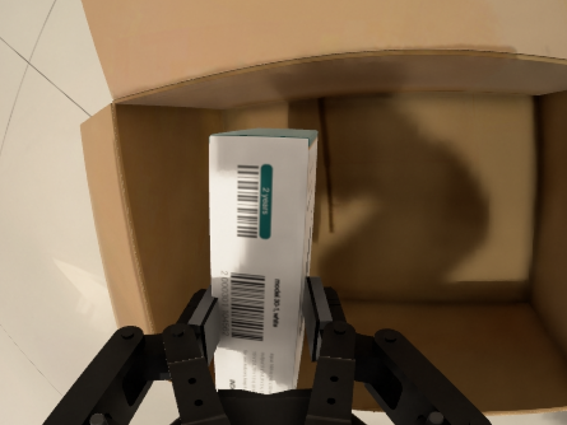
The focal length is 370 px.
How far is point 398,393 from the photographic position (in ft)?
0.41

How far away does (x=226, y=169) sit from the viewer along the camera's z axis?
0.450ft

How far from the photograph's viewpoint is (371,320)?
1.192ft

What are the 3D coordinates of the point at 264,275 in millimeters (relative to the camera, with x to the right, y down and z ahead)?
(-8, 25, 146)

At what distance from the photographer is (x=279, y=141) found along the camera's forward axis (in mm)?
132

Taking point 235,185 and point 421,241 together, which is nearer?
point 235,185

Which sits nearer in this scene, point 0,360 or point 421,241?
point 421,241

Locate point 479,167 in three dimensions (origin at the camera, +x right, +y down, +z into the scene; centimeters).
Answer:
(20.2, -4.8, 34.3)

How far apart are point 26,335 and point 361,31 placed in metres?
0.84

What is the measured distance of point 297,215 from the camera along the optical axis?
13.8cm

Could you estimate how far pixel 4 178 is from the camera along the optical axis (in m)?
0.55

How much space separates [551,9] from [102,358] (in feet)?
0.87

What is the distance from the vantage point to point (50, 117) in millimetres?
490

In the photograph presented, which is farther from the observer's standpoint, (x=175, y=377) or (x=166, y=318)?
(x=166, y=318)

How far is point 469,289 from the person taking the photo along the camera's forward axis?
1.215 feet

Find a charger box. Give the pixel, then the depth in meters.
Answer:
(242, 266), 0.146 meters

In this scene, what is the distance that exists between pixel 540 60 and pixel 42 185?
2.138 feet
